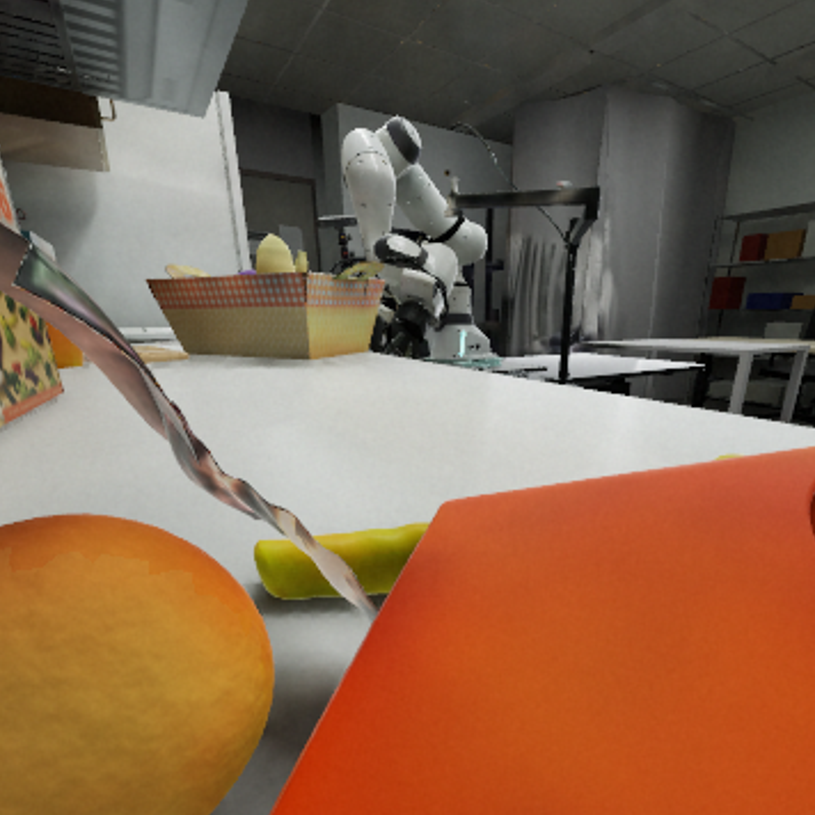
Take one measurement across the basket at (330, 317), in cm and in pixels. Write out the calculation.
True span ~ 28.9 cm
Opposite edges: (162, 312), (377, 309)
Apparent span = sqrt((377 - 162)**2 + (312 - 309)**2) = 215 px
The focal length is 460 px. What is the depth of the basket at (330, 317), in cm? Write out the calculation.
Depth = focal length * true span / apparent span = 460 * 28.9 / 215 = 61.8 cm
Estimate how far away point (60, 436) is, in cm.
22.3
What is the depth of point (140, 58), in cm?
95.7
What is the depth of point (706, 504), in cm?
6.0
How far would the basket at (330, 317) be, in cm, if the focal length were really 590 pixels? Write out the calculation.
Depth = focal length * true span / apparent span = 590 * 28.9 / 215 = 79.3 cm
